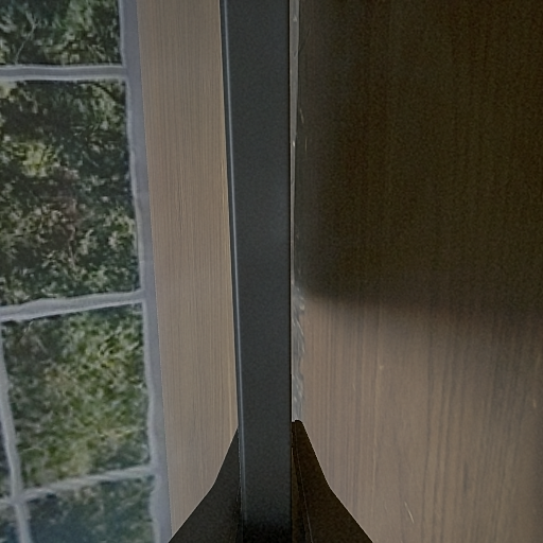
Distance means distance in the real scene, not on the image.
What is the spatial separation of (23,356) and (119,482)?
0.593 feet

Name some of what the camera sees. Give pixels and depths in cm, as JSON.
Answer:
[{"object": "whiteboard", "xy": [266, 364], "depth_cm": 11.8}]

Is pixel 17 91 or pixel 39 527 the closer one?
pixel 17 91

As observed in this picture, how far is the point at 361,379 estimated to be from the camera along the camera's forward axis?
1.029ft

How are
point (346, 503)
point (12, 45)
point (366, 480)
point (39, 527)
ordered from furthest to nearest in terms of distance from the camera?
point (39, 527)
point (12, 45)
point (346, 503)
point (366, 480)

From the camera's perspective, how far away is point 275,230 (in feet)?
0.353

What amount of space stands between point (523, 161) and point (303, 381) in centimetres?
19.8

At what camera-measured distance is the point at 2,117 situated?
522mm

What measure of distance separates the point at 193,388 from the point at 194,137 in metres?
0.217

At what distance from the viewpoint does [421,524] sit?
0.944 feet

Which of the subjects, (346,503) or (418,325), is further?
(346,503)

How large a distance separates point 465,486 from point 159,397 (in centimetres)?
44.5

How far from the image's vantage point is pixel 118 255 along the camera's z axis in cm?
59.4

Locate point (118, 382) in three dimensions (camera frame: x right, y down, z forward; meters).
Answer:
(-0.150, 0.109, 0.636)

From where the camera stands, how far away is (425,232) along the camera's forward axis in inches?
10.03

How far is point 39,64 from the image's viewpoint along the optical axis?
52.1cm

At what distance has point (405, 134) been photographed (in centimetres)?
25.6

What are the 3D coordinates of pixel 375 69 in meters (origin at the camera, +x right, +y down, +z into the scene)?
(0.043, -0.083, 0.267)
